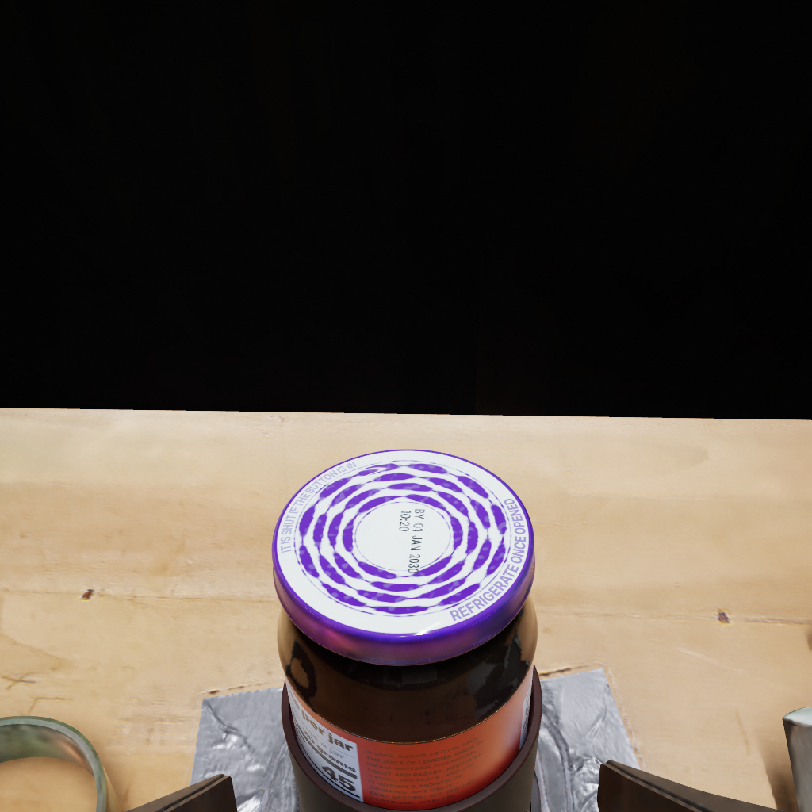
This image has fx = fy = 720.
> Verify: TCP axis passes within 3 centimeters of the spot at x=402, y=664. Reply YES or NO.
YES
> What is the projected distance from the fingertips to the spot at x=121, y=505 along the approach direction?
Approx. 23.7 centimeters
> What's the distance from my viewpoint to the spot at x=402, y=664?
Approx. 15.9 centimeters
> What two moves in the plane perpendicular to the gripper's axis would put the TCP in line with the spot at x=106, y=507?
Left 16.2 centimeters, down 7.5 centimeters
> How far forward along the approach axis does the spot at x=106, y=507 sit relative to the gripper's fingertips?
Approx. 23.7 centimeters
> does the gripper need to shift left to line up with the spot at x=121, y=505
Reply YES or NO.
YES
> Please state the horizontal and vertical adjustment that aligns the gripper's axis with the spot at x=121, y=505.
Left 15.4 centimeters, down 7.5 centimeters
